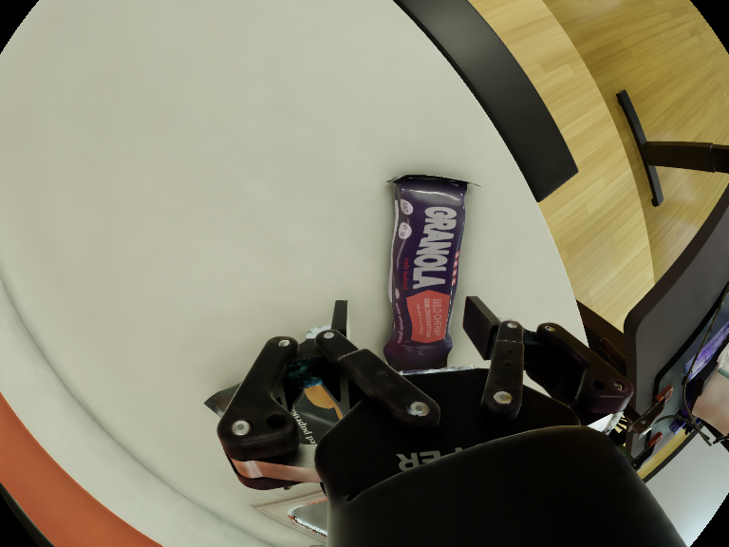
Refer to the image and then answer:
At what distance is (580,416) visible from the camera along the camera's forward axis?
0.074m

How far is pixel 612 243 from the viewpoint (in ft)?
3.496

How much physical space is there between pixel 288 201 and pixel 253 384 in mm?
128

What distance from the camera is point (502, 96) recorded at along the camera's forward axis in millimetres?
174

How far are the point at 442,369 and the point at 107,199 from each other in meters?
0.278

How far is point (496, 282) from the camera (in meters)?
0.201

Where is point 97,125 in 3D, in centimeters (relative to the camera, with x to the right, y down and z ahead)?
(-23.3, -12.9, 15.6)

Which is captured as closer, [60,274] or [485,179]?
[485,179]

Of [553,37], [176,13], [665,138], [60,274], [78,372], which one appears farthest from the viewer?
[665,138]

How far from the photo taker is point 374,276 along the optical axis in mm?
199

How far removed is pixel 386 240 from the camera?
192mm

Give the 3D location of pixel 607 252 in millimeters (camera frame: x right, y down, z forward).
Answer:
(1185, -104, 1079)

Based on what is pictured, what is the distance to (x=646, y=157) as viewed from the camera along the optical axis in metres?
0.855

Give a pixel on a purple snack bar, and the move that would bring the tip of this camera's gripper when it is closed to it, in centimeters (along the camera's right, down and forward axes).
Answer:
(416, 229), offset (0.6, -4.8, 0.0)

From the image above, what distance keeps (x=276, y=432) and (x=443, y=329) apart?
14.9 centimetres

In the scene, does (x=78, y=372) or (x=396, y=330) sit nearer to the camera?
(x=396, y=330)

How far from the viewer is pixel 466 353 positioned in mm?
220

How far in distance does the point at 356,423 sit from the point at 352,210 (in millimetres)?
137
